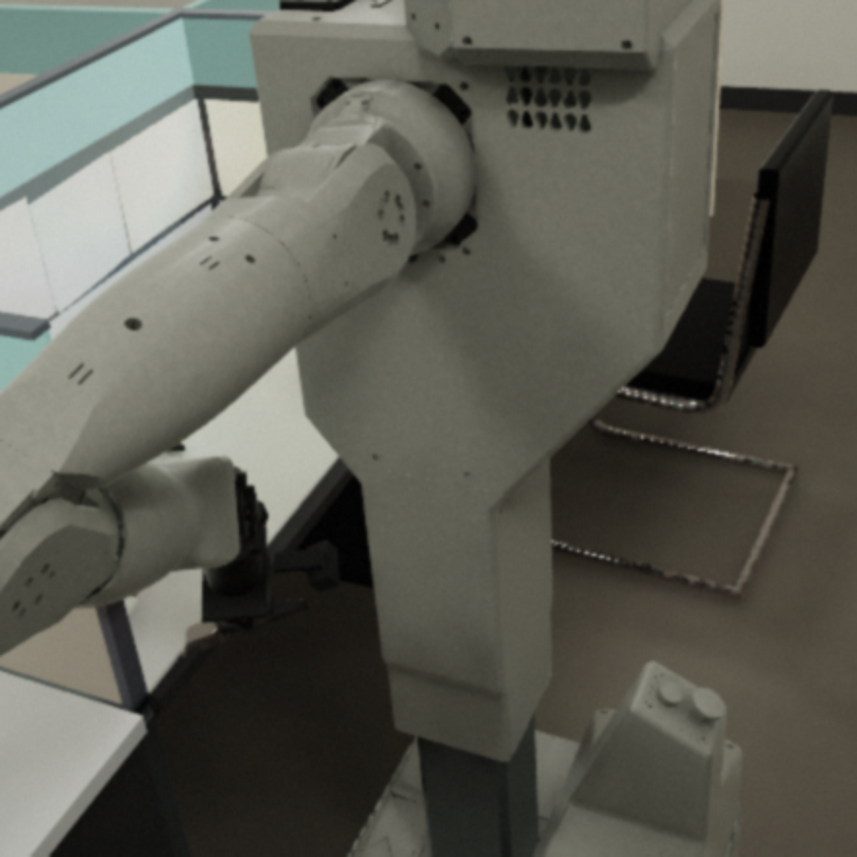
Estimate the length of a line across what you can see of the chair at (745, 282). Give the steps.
Real span ≈ 58.8 cm
Endpoints: (665, 409), (827, 153)
Apparent span = √((827 - 665)² + (409 - 153)²) = 303 px
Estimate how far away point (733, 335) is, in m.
2.16
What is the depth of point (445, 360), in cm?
118.7
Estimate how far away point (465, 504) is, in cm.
127.2
